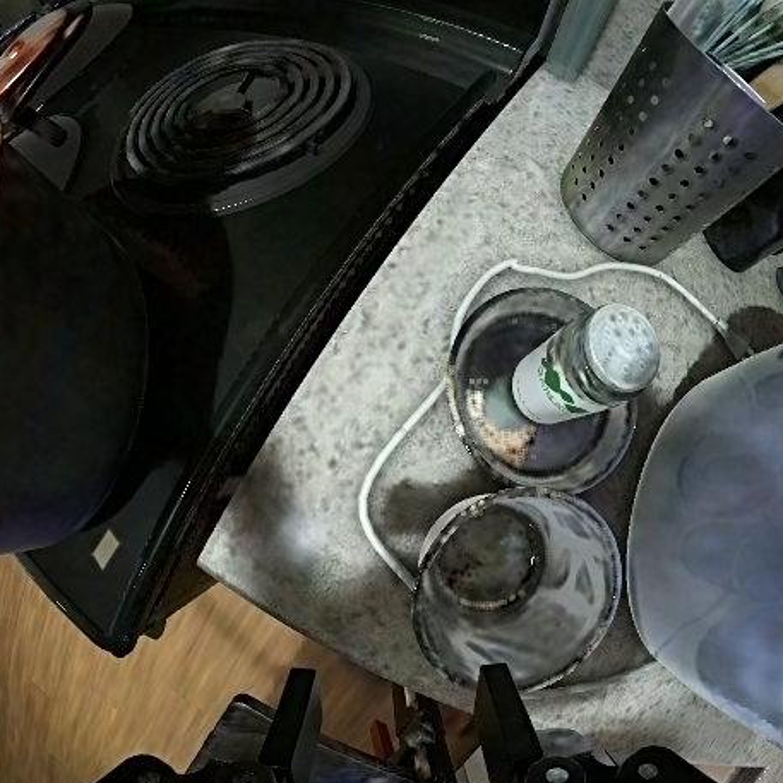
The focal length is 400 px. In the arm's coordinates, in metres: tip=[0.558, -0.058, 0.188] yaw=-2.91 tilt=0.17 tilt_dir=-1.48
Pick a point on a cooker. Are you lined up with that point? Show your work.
Cooker: at (735, 504)
Going straight down, the gripper lands at: (389, 565)
Offset right in the image ≈ 0.161 m
Offset up in the image ≈ 0.040 m
Image right, in the arm's axes = (cos(yaw), sin(yaw)) = (cos(-2.91), sin(-2.91)) = (-0.973, -0.230)
Image up, in the arm's axes = (-sin(yaw), cos(yaw)) = (0.230, -0.973)
Move = offset right × image right + offset up × image up = 0.161 × (-0.973, -0.230) + 0.040 × (0.230, -0.973) = (-0.147, -0.076) m
New position = tip + move = (0.558, -0.058) + (-0.147, -0.076) = (0.411, -0.134) m
Length of the move = √((-0.147)² + (-0.076)²) = 0.165 m
Lined up (within 0.02 m)? 0.165 ≥ 0.02, so no
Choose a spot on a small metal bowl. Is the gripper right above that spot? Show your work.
Small metal bowl: at (478, 607)
Going straight down, the gripper lands at: (389, 565)
Offset right in the image ≈ 0.059 m
Offset up in the image ≈ -0.030 m
Image right, in the arm's axes = (cos(yaw), sin(yaw)) = (cos(-2.91), sin(-2.91)) = (-0.973, -0.230)
Image up, in the arm's axes = (-sin(yaw), cos(yaw)) = (0.230, -0.973)
Move = offset right × image right + offset up × image up = 0.059 × (-0.973, -0.230) + (-0.030) × (0.230, -0.973) = (-0.064, 0.016) m
New position = tip + move = (0.558, -0.058) + (-0.064, 0.016) = (0.494, -0.042) m
Length of the move = √((-0.064)² + 0.016²) = 0.066 m
Lined up (within 0.02 m)? 0.066 ≥ 0.02, so no
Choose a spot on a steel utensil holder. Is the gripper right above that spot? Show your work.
Steel utensil holder: at (633, 172)
Going straight down, the gripper lands at: (389, 565)
Offset right in the image ≈ 0.156 m
Offset up in the image ≈ 0.243 m
Image right, in the arm's axes = (cos(yaw), sin(yaw)) = (cos(-2.91), sin(-2.91)) = (-0.973, -0.230)
Image up, in the arm's axes = (-sin(yaw), cos(yaw)) = (0.230, -0.973)
Move = offset right × image right + offset up × image up = 0.156 × (-0.973, -0.230) + 0.243 × (0.230, -0.973) = (-0.096, -0.272) m
New position = tip + move = (0.558, -0.058) + (-0.096, -0.272) = (0.462, -0.330) m
Length of the move = √((-0.096)² + (-0.272)²) = 0.288 m
Lined up (within 0.02 m)? 0.288 ≥ 0.02, so no
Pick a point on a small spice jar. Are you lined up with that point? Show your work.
Small spice jar: at (559, 360)
Going straight down, the gripper lands at: (389, 565)
Offset right in the image ≈ 0.078 m
Offset up in the image ≈ 0.112 m
Image right, in the arm's axes = (cos(yaw), sin(yaw)) = (cos(-2.91), sin(-2.91)) = (-0.973, -0.230)
Image up, in the arm's axes = (-sin(yaw), cos(yaw)) = (0.230, -0.973)
Move = offset right × image right + offset up × image up = 0.078 × (-0.973, -0.230) + 0.112 × (0.230, -0.973) = (-0.050, -0.127) m
New position = tip + move = (0.558, -0.058) + (-0.050, -0.127) = (0.508, -0.185) m
Length of the move = √((-0.050)² + (-0.127)²) = 0.136 m
Lined up (within 0.02 m)? 0.136 ≥ 0.02, so no
